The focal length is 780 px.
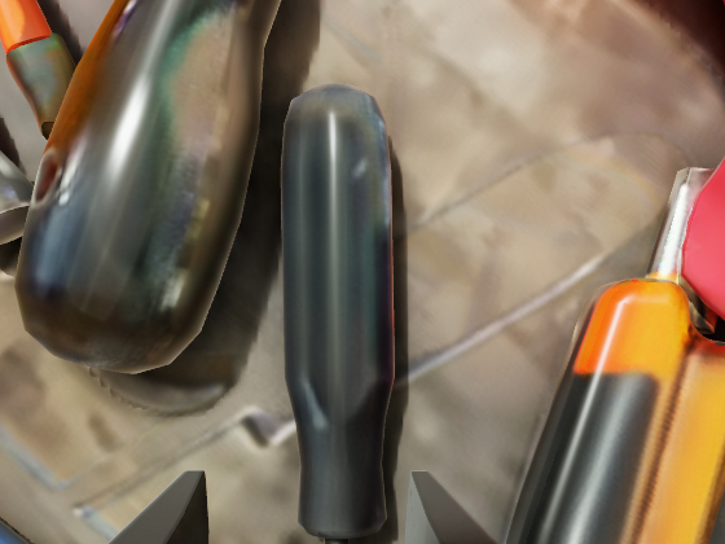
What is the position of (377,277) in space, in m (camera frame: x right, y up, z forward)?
(0.003, -0.001, 0.138)

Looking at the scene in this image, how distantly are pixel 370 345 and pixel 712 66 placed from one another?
9.3 centimetres

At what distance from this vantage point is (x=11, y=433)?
5.88 inches

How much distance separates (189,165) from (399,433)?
67mm

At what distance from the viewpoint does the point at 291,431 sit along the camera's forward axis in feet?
0.500

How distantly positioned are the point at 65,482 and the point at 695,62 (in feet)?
0.496

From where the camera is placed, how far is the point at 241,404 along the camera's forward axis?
5.99 inches

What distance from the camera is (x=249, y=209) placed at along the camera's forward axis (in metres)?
0.154

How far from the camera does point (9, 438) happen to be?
0.149 metres

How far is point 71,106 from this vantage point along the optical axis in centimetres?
12.6

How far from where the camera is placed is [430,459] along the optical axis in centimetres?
15.3

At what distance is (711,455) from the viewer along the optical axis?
137 millimetres

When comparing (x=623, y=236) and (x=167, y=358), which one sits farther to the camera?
(x=623, y=236)

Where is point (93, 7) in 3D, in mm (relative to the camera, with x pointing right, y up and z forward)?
(-54, 53, 155)

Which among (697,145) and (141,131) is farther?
(697,145)

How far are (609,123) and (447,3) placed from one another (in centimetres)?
4.1

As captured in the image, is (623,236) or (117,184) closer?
(117,184)
